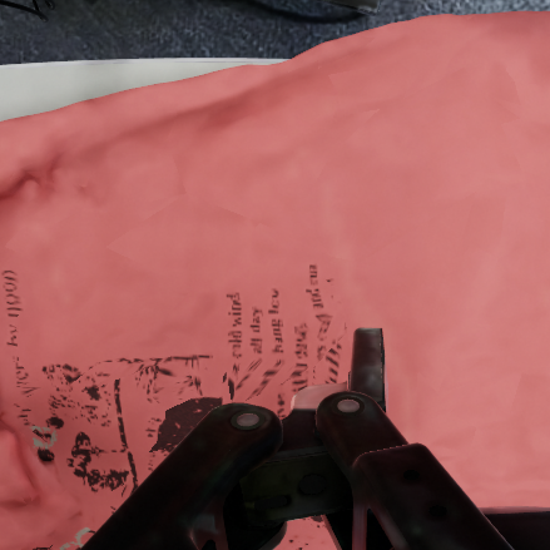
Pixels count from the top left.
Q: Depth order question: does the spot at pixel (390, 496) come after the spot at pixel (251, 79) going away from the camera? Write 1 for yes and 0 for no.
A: 0
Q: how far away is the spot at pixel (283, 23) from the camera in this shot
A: 944 mm
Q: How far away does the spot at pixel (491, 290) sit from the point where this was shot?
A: 283 mm
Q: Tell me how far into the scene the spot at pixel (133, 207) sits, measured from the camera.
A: 276 mm
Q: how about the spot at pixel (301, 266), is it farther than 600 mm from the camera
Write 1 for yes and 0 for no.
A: 0
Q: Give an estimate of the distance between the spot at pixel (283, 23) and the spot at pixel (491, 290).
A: 771 mm
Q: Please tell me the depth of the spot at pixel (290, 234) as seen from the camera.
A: 278 mm
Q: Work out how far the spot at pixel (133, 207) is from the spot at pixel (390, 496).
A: 213 mm
